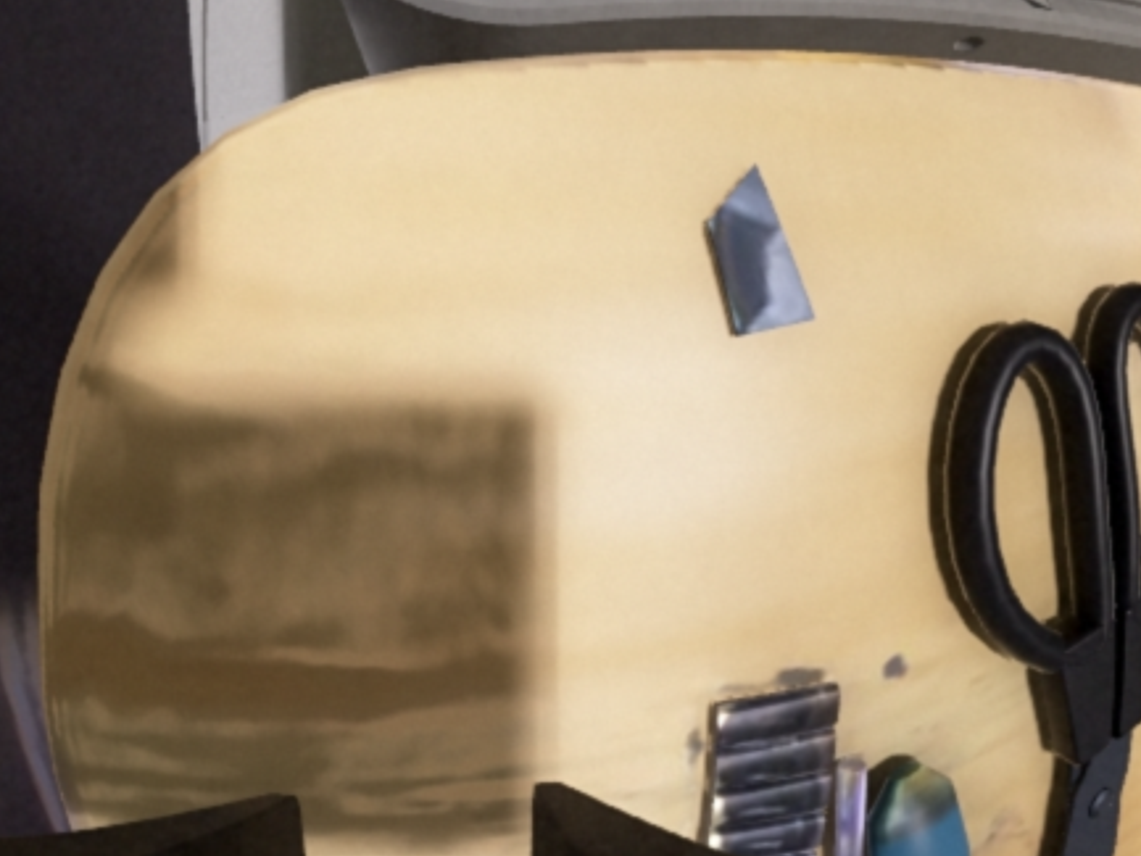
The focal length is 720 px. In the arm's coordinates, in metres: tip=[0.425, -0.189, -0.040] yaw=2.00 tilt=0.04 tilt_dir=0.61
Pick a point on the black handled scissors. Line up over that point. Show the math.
Black handled scissors: at (1068, 657)
Going straight down, the gripper lands at: (437, 711)
Offset right in the picture ≈ 0.099 m
Offset up in the picture ≈ 0.001 m
Picture right, in the arm's axes = (cos(yaw), sin(yaw)) = (cos(2.00), sin(2.00)) = (-0.416, 0.909)
Picture up, in the arm's axes = (-sin(yaw), cos(yaw)) = (-0.909, -0.416)
Move = offset right * picture right + offset up * picture up = 0.099 * (-0.416, 0.909) + 0.001 * (-0.909, -0.416) = (-0.042, 0.090) m
Target = tip + move = (0.425, -0.189) + (-0.042, 0.090) = (0.383, -0.099) m
Distance to move = sqrt((-0.042)^2 + 0.090^2) = 0.099 m
Lined up before moving (within 0.02 m)? 0.099 >= 0.02, so no
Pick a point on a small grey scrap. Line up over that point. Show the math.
Small grey scrap: at (747, 280)
Going straight down, the gripper lands at: (437, 711)
Offset right in the picture ≈ 0.041 m
Offset up in the picture ≈ 0.059 m
Picture right, in the arm's axes = (cos(yaw), sin(yaw)) = (cos(2.00), sin(2.00)) = (-0.416, 0.909)
Picture up, in the arm's axes = (-sin(yaw), cos(yaw)) = (-0.909, -0.416)
Move = offset right * picture right + offset up * picture up = 0.041 * (-0.416, 0.909) + 0.059 * (-0.909, -0.416) = (-0.071, 0.013) m
Target = tip + move = (0.425, -0.189) + (-0.071, 0.013) = (0.354, -0.176) m
Distance to move = sqrt((-0.071)^2 + 0.013^2) = 0.072 m
Lined up before moving (within 0.02 m)? 0.072 >= 0.02, so no
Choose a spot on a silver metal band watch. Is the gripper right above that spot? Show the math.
Silver metal band watch: at (768, 807)
Going straight down, the gripper lands at: (437, 711)
Offset right in the picture ≈ 0.048 m
Offset up in the picture ≈ -0.018 m
Picture right, in the arm's axes = (cos(yaw), sin(yaw)) = (cos(2.00), sin(2.00)) = (-0.416, 0.909)
Picture up, in the arm's axes = (-sin(yaw), cos(yaw)) = (-0.909, -0.416)
Move = offset right * picture right + offset up * picture up = 0.048 * (-0.416, 0.909) + (-0.018) * (-0.909, -0.416) = (-0.004, 0.051) m
Target = tip + move = (0.425, -0.189) + (-0.004, 0.051) = (0.421, -0.138) m
Distance to move = sqrt((-0.004)^2 + 0.051^2) = 0.051 m
Lined up (within 0.02 m)? 0.051 >= 0.02, so no
